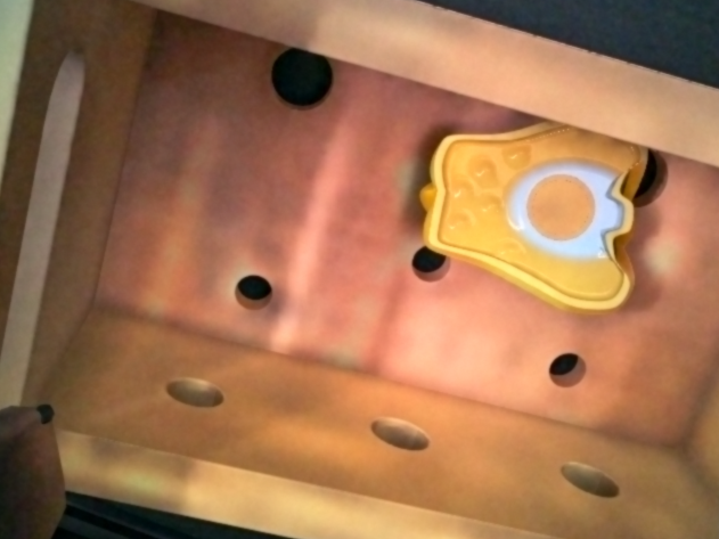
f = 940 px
[request] Which has the larger distance to the camera, point column 415, row 529 or point column 160, row 198? Use a full sentence.
[reply] For point column 415, row 529 versus point column 160, row 198, the deeper object is point column 160, row 198.
[request] what depth is the yellow toy at column 492, row 201 at
Measure in inches. Roughly is fine. Use a full sentence.
[reply] Looking through the camera, the yellow toy at column 492, row 201 is about 9 inches away.
[request] What's the range from the camera to point column 46, row 446, in inches? Roughly is fine. Use a full sentence.
[reply] In this image, the depth of point column 46, row 446 is roughly 4 inches.
[request] What's the camera's distance to point column 597, row 189, in inches? Roughly is fine. Use a full sentence.
[reply] Point column 597, row 189 lies at roughly 9 inches from the camera.
[request] How far is the yellow toy at column 492, row 201 from point column 597, row 189, in inches? Roughly is fine. Use a full sentence.
[reply] Point column 597, row 189 lies at a distance from the yellow toy at column 492, row 201 of about 1 inch.
[request] Tell me the distance from the viewpoint to point column 684, row 309. Measure in inches. Roughly is fine. Use a full sentence.
[reply] The estimated depth of point column 684, row 309 from the camera is 11 inches.
[request] Estimate depth: point column 362, row 255. Measure in inches. Roughly is fine. Use a full sentence.
[reply] Seen from the camera, point column 362, row 255 lies at a depth of 10 inches.
[request] Tell me if point column 505, row 332 is nearer to the camera than 20 inches.
[reply] yes
